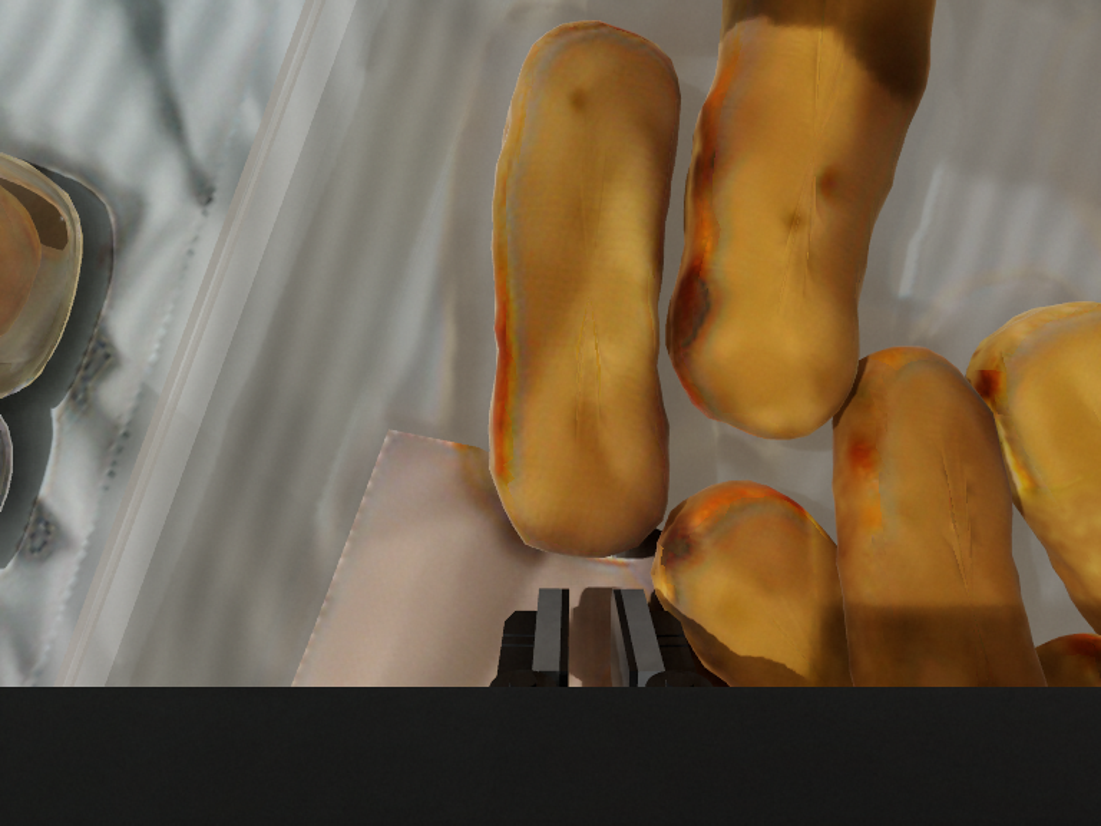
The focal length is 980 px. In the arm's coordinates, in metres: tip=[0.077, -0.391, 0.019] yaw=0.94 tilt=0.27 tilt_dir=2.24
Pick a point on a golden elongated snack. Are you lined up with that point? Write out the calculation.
Golden elongated snack: pixel (607, 271)
Going straight down, the gripper lands at: (580, 618)
Offset right in the picture ≈ 0.004 m
Offset up in the picture ≈ 0.080 m
Picture right, in the arm's axes = (cos(yaw), sin(yaw)) = (cos(0.94), sin(0.94)) = (0.590, 0.808)
Picture up, in the arm's axes = (-sin(yaw), cos(yaw)) = (-0.808, 0.590)
Move = offset right × picture right + offset up × picture up = 0.004 × (0.590, 0.808) + 0.080 × (-0.808, 0.590) = (-0.062, 0.050) m
Goal = tip + move = (0.077, -0.391) + (-0.062, 0.050) = (0.015, -0.341) m
Distance to move = √((-0.062)² + 0.050²) = 0.080 m
Lined up (within 0.02 m)? 0.080 ≥ 0.02, so no
